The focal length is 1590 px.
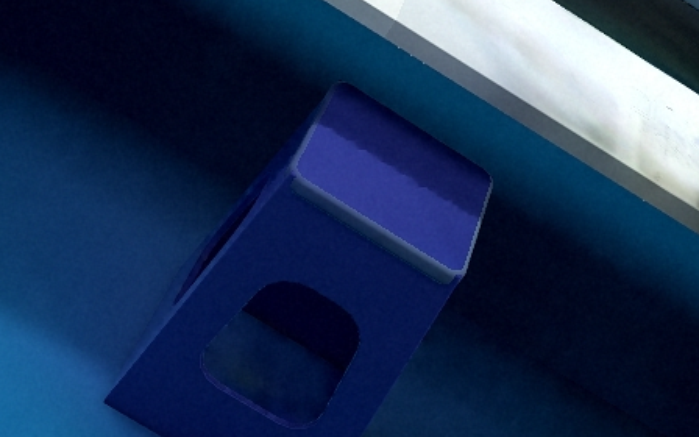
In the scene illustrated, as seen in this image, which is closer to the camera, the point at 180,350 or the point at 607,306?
the point at 180,350

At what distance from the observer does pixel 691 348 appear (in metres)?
3.437

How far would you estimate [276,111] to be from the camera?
3271 millimetres

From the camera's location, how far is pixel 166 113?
3.083 metres

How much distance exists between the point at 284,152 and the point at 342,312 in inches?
14.90

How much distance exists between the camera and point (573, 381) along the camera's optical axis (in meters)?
3.141

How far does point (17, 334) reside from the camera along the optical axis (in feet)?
8.226

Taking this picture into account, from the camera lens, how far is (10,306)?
2.540m

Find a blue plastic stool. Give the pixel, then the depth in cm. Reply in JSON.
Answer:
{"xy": [353, 298], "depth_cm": 231.3}

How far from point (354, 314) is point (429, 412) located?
23.30 inches

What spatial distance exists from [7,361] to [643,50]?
113.7 cm

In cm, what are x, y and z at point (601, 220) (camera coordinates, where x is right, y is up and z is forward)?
(57.6, -0.5, 361.5)

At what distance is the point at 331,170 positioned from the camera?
2279 millimetres

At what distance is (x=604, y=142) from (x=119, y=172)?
0.968m

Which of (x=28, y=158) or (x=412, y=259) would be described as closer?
(x=412, y=259)

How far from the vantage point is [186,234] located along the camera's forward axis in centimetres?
286.8

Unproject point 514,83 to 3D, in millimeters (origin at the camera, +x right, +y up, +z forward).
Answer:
(241, 197, 2321)
